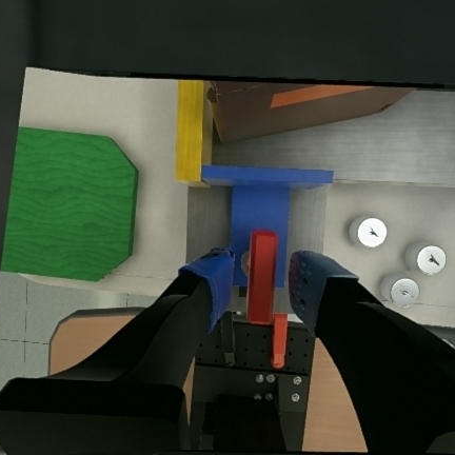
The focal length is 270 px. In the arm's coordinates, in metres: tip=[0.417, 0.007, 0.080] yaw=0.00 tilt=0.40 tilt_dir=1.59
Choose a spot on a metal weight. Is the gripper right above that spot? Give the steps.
Metal weight: at (369, 230)
Where the gripper would land: (258, 255)
Error right in the image ≈ 0.091 m
Error up in the image ≈ 0.012 m
Image right, in the arm's axes = (cos(yaw), sin(yaw)) = (cos(0.00), sin(0.00)) = (1.000, 0.000)
Image up, in the arm's axes = (-sin(yaw), cos(yaw)) = (0.000, 1.000)
Move = error right × image right + error up × image up = 0.091 × (1.000, 0.000) + 0.012 × (0.000, 1.000) = (0.091, 0.012) m
New position = tip + move = (0.417, 0.007) + (0.091, 0.012) = (0.508, 0.019) m
Length of the move = √(0.091² + 0.012²) = 0.092 m
Lined up (within 0.02 m)? 0.092 ≥ 0.02, so no
